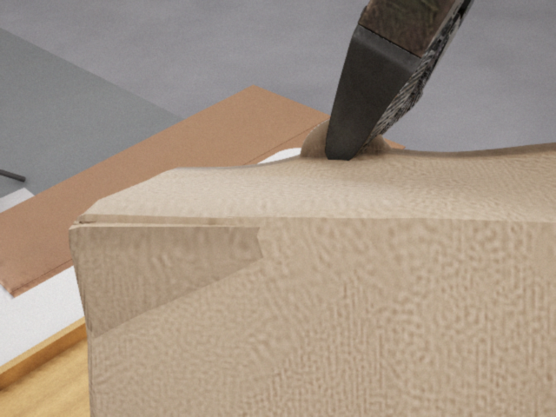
measured distance the spot at <350, 47> to the wooden tray wall located at <75, 331> - 0.424m
the spot at <261, 283> → the spot at <78, 238> length - 0.058m
line length the spot at <525, 170> to the spot at <170, 333> - 0.133m
the wooden tray wall located at <75, 331> z-depth - 0.550m
closest to lens, the spot at <525, 170> or the spot at <379, 255> - the spot at <379, 255>
the spot at <153, 380> observed depth - 0.201m
